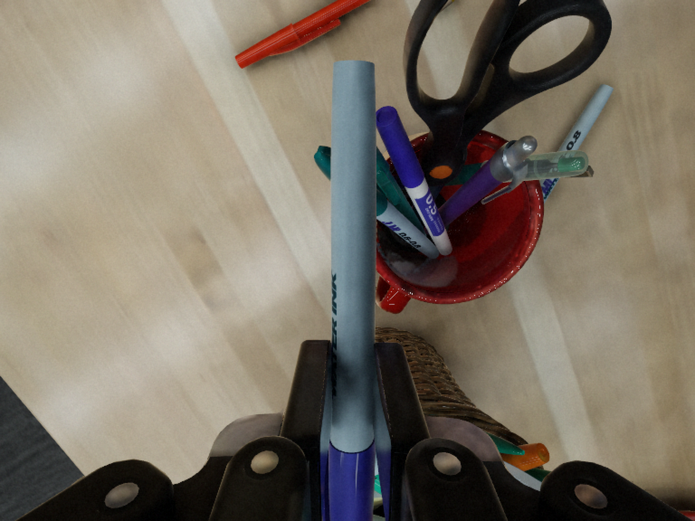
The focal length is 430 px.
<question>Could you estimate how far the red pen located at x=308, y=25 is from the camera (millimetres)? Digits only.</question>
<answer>252</answer>
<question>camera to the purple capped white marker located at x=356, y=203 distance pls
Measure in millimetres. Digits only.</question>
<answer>90</answer>
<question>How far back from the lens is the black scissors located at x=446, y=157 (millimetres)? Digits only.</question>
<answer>200</answer>
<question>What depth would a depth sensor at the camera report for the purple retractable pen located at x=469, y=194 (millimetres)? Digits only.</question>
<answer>211</answer>
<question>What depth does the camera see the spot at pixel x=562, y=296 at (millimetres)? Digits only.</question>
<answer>321</answer>
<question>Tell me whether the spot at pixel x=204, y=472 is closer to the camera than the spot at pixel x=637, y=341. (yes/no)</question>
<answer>Yes</answer>
